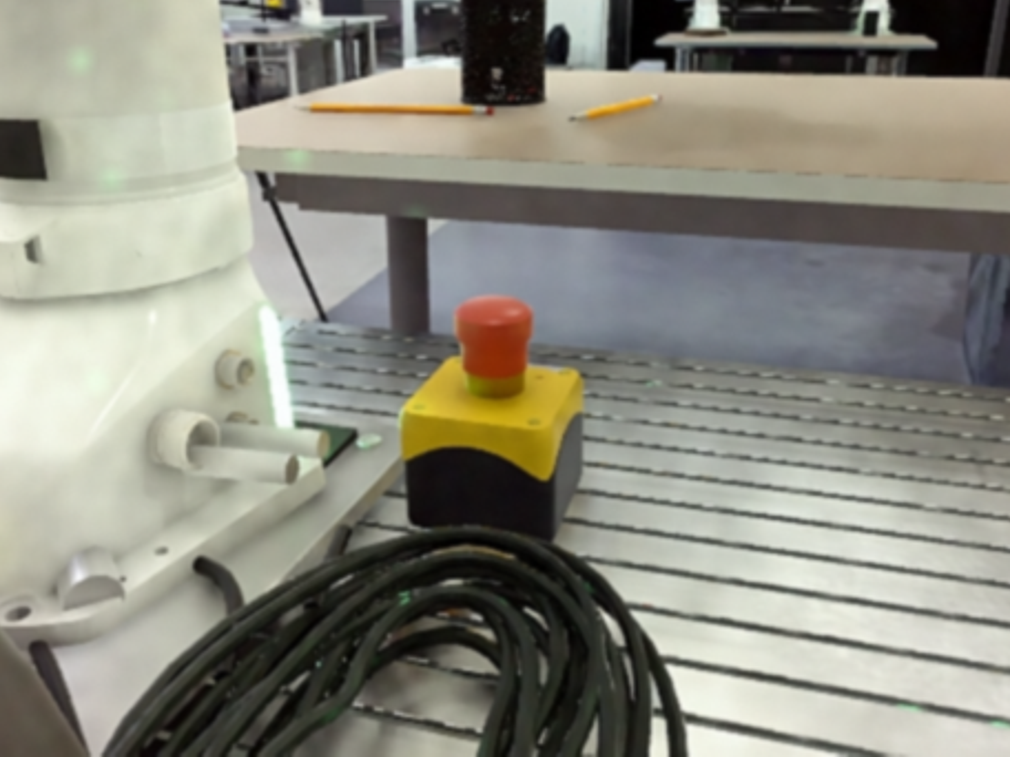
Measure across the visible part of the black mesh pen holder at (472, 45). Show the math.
Real size ≈ 7.8 cm
Opposite edges: (461, 48), (544, 48)
Apparent size = 544 - 461 = 83 px
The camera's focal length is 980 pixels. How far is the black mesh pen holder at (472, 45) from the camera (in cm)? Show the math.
Distance from the camera = focal length * real size / apparent size = 980 * 7.8 / 83 = 92.1 cm
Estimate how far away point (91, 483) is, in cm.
37.3
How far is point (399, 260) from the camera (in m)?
1.020
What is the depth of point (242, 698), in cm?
31.6
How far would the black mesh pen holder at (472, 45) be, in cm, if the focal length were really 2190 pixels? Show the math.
Distance from the camera = focal length * real size / apparent size = 2190 * 7.8 / 83 = 205.8 cm
